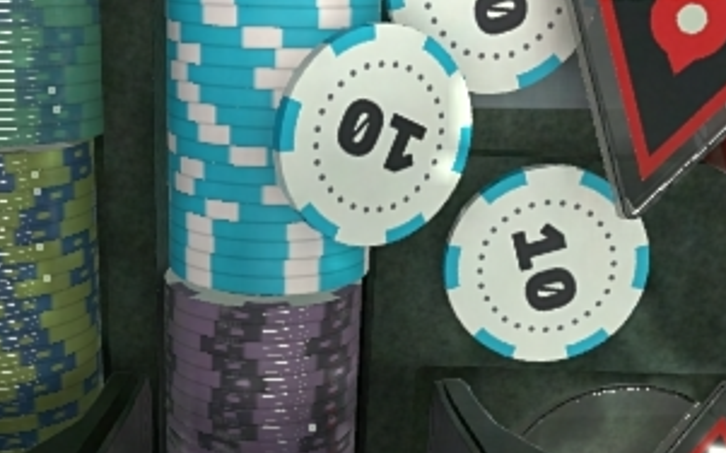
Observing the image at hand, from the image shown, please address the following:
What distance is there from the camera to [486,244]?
0.635ft

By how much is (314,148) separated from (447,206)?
0.035 meters

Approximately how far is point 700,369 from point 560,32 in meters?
0.074

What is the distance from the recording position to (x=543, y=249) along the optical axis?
0.194 m

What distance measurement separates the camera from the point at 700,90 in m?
0.169

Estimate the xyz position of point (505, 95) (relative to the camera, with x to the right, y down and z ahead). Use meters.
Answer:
(0.027, -0.025, 0.194)

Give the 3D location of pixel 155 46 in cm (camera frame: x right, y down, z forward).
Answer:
(-3.9, -3.3, 18.7)

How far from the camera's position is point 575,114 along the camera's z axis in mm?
198

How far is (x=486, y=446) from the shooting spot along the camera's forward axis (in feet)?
0.501

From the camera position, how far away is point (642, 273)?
19.7cm

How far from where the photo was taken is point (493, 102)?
19.4 cm

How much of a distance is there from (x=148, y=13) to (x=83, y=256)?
0.047 metres

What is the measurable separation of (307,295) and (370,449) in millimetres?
40

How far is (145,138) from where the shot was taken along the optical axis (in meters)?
0.188

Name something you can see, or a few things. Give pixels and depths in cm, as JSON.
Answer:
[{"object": "light blue poker chip roll", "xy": [223, 210], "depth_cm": 17.6}, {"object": "white poker chip", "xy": [507, 244], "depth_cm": 19.4}]
